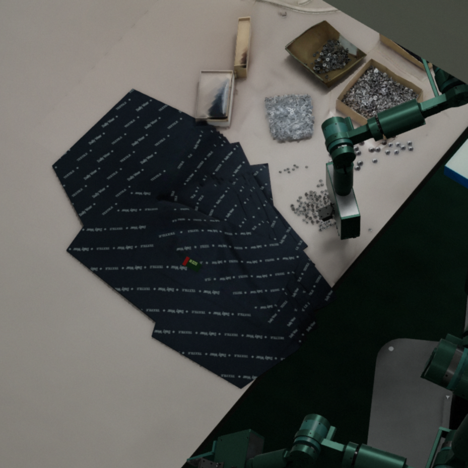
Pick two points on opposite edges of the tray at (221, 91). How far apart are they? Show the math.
Real span ≈ 8.2 cm
Opposite edges: (197, 96), (232, 100)
Span in the image = √((232 - 197)² + (100 - 96)²) = 35 px
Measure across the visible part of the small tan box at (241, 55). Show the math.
Real span ≈ 15.5 cm
Opposite edges: (239, 79), (245, 17)
Span in the image = √((245 - 239)² + (79 - 17)²) = 62 px
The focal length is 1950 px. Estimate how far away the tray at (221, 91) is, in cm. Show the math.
Depth = focal length × real span / span in the image = 1950 × 8.2 / 35 = 456.9 cm
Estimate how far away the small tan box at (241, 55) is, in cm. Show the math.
Depth = focal length × real span / span in the image = 1950 × 15.5 / 62 = 487.5 cm
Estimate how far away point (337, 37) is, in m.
4.691
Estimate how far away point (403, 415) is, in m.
4.621
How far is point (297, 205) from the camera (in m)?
4.477
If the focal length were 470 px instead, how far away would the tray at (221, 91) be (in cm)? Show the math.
Depth = focal length × real span / span in the image = 470 × 8.2 / 35 = 110.1 cm
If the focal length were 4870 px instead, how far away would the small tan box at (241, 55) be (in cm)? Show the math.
Depth = focal length × real span / span in the image = 4870 × 15.5 / 62 = 1217.5 cm
